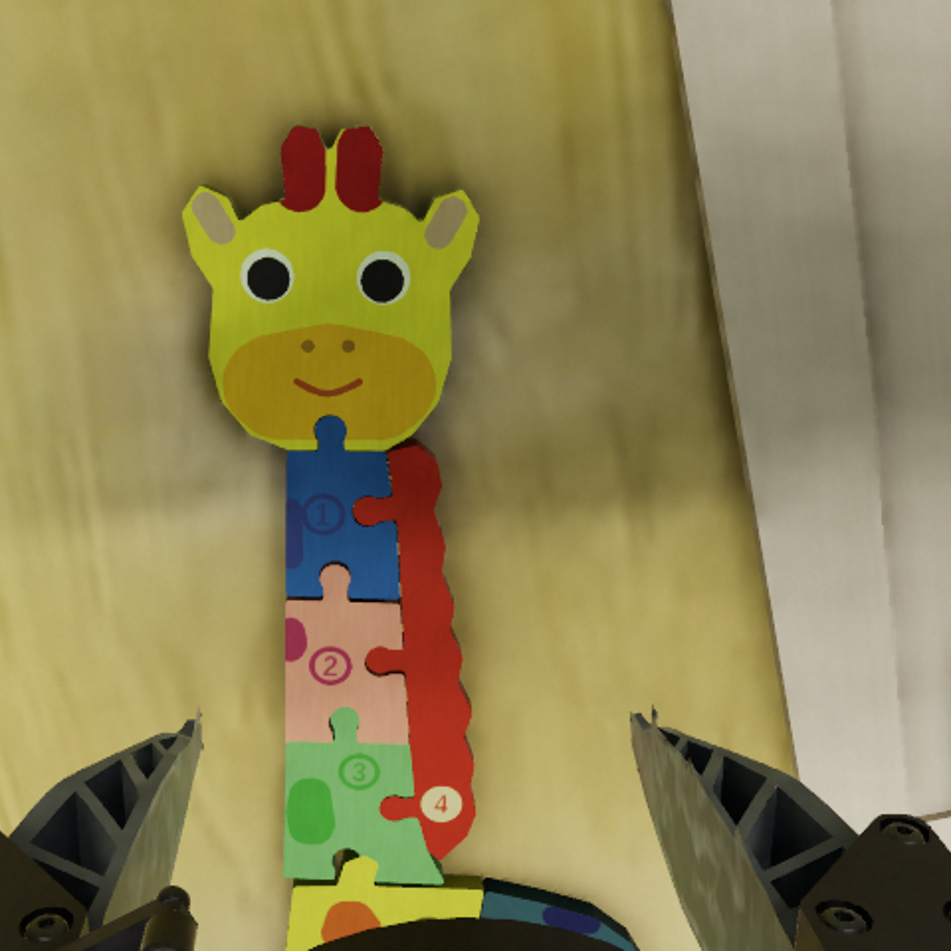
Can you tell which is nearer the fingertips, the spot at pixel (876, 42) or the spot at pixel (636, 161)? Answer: Pretty sure it's the spot at pixel (636, 161).
